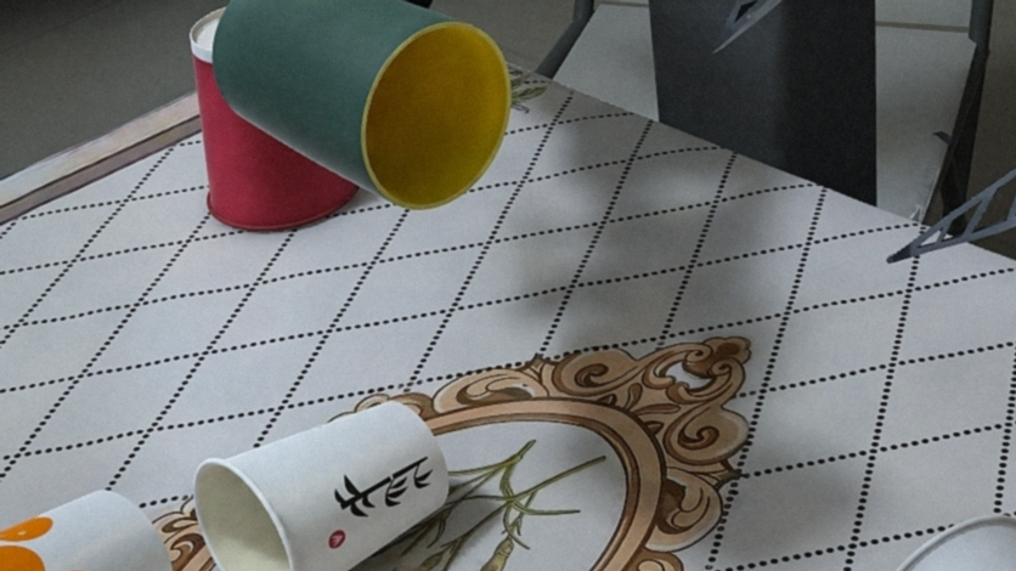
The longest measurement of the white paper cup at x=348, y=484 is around 11 cm.
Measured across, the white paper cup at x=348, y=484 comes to 6 cm.
